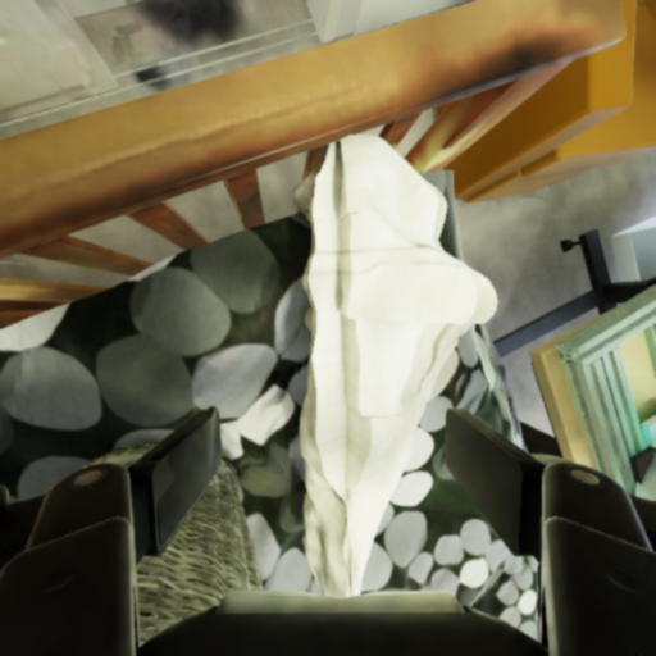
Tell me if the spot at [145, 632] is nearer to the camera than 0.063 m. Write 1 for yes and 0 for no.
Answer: 0
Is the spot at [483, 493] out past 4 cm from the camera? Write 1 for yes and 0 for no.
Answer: 1
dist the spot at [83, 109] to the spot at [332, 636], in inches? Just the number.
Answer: 58.3
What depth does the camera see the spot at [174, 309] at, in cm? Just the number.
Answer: 26.4
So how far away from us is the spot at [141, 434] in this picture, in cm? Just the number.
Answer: 30.2
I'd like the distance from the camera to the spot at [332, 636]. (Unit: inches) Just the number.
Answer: 1.1
